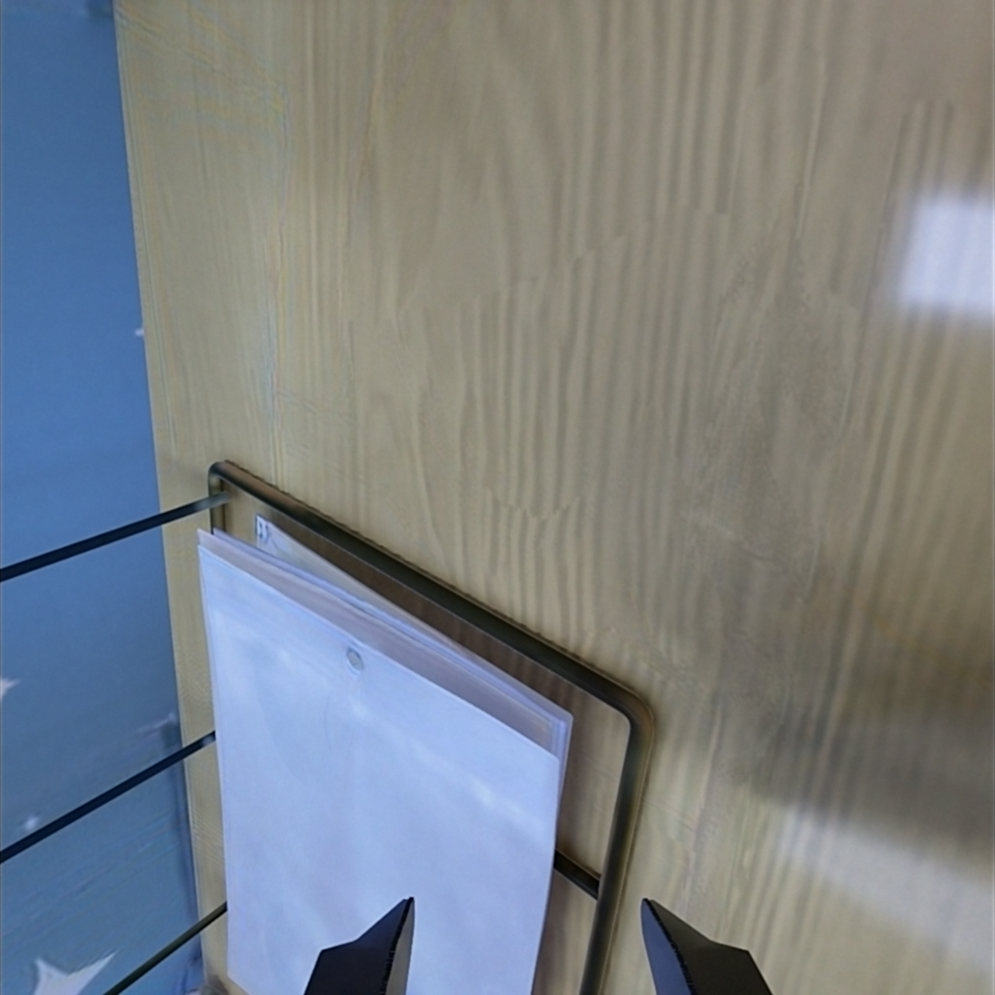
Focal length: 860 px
Q: Determine if the end effector, advanced 20 centimeters along its pointing direction, would still be short of the black wire storage rack at (493, 628). Format: JSON
A: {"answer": false}
Q: does the white rectangular packet at (390, 793) fall within 6 centimeters of gripper tips
Format: JSON
A: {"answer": false}
Q: Quick one: gripper-relative move to pixel (137, 526), all three components in centimeters? Format: JSON Positive means right and down and forward.
A: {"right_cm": -14.2, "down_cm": -7.5, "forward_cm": 14.1}
Q: how far is pixel (211, 510) in front of gripper along the direction its pointing
Give it in centimeters. Format: JSON
A: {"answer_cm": 17.7}
Q: Quick sanity check: is pixel (473, 616) closer than 7.4 centimeters to the end effector tips? Format: JSON
A: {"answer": false}
Q: For a straight-on approach to the black wire storage rack at (493, 628), what lateral and vertical repositioning does the gripper need first in centimeters? Format: JSON Positive means right and down.
A: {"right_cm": -0.8, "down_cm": -4.8}
Q: vertical distance from gripper axis to pixel (211, 510) (gripper frame) in centimeters? Format: JSON Use signs: + is down.
A: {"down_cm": -8.0}
Q: left/right distance from the fingertips to pixel (211, 510)
Give it in centimeters. Format: JSON Count right as positive.
A: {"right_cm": -12.6}
